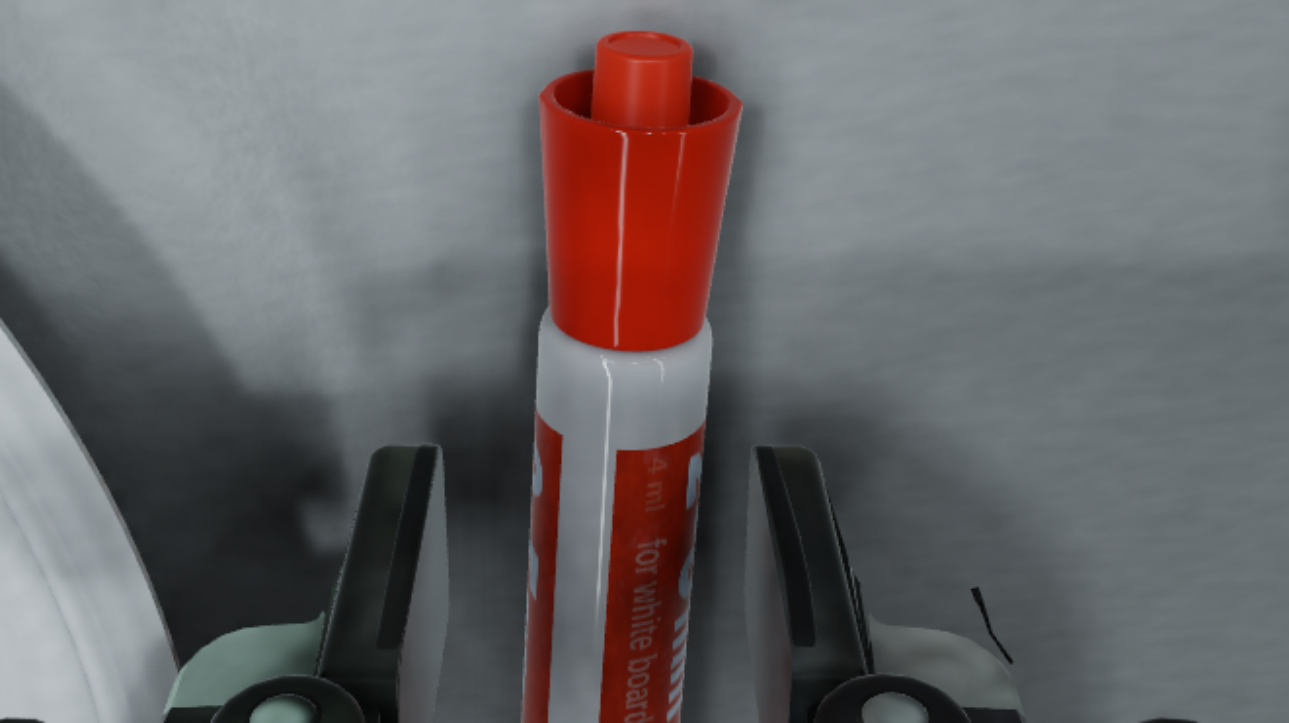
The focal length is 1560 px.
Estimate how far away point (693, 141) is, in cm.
13.9
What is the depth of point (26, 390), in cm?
13.5
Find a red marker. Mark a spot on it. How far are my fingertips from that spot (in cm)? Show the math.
Where the fingertips would meet: at (594, 520), depth ≈ 16.4 cm
Red marker: at (601, 494), depth ≈ 15.3 cm
Ahead = object depth − fingertip depth = 15.3 − 16.4 = -1.1 cm
Right of the fingertips ≈ 0.1 cm
Down from the fingertips ≈ -0.5 cm
Total distance = √(ahead² + right² + down²) = √((-1.1)² + 0.1² + (-0.5)²) = 1.2 cm
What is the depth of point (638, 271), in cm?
14.4
